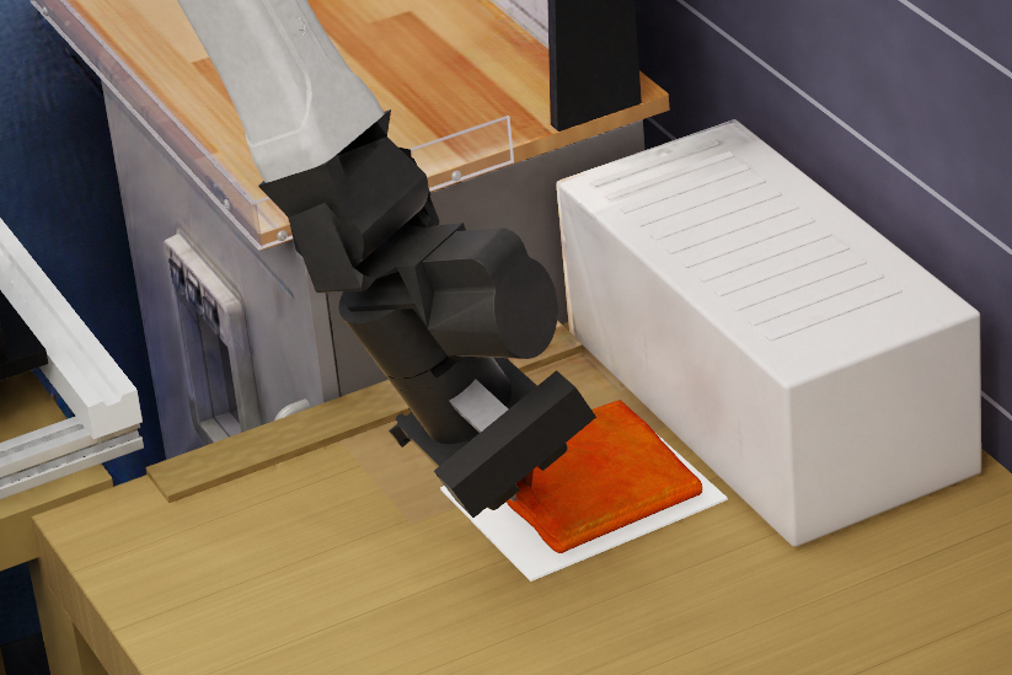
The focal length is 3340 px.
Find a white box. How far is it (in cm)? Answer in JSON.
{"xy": [770, 390], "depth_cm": 196.4}
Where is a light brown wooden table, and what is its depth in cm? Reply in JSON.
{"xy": [202, 467], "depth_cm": 213.4}
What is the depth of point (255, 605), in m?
2.018
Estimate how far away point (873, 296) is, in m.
2.009
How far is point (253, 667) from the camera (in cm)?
196.9
